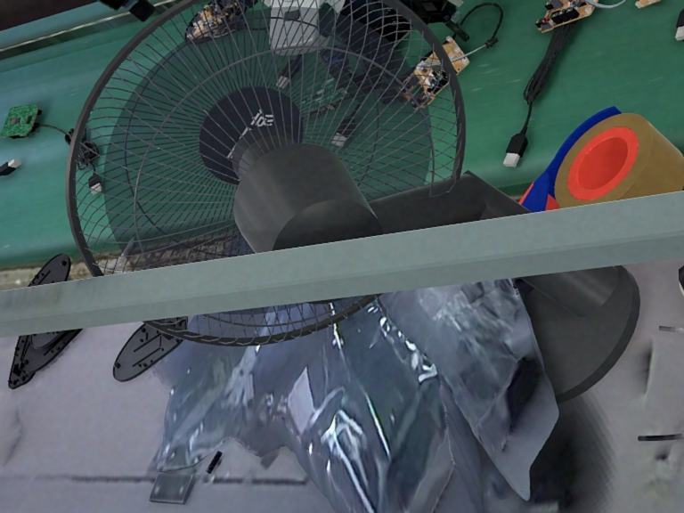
Prompt: camera distance: the dark grey fan seen at column 287, row 90 less than the green circuit board seen at column 33, row 110?
Response: yes

Prompt: Give me the range from the camera to the surface at column 432, row 207. I need it in metres. Just the number.
Response: 1.85

Prompt: I want to know how far the surface at column 468, row 343 is from the camera. I need it in metres. Just the number.
Response: 1.97

Prompt: Need depth of the surface at column 453, row 346 from the camera. I need it in metres. Just the number.
Response: 1.99

